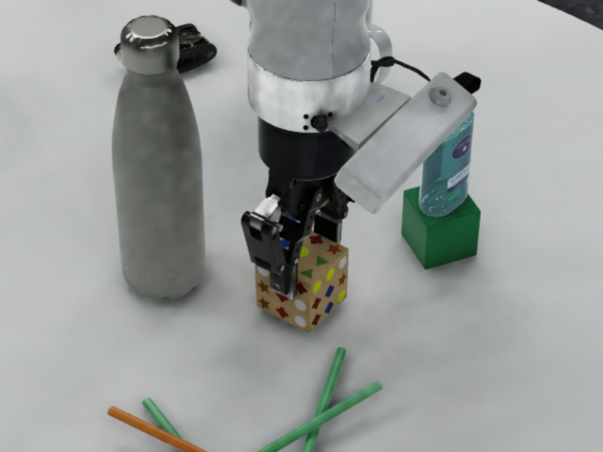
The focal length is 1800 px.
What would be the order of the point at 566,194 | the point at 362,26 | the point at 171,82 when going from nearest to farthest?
the point at 362,26
the point at 171,82
the point at 566,194

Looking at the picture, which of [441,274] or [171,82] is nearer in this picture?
[171,82]

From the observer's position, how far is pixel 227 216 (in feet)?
5.086

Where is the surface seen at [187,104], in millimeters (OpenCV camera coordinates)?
(-87, -92, 1365)

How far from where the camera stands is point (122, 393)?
55.00 inches

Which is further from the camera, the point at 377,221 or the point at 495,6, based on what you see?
the point at 495,6

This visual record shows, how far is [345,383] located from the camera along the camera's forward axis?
1406 mm

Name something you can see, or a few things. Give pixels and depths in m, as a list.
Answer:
- green block [439,248]: 1.490 m
- grey bottle [171,203]: 1.399 m
- orange stick [175,442]: 1.327 m
- green stick [347,405]: 1.363 m

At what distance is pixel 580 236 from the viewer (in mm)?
1533

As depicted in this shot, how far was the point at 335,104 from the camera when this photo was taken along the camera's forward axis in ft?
4.184

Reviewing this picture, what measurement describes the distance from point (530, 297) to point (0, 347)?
0.432 meters

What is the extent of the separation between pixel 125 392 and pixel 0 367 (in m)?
0.104

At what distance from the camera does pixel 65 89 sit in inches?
66.13

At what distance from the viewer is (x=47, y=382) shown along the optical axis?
1.405 m

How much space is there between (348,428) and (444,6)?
565mm

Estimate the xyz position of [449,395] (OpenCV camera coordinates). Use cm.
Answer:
(11.5, 13.1, 139.7)

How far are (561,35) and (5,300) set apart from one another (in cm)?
61.7

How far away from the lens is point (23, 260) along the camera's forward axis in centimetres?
150.8
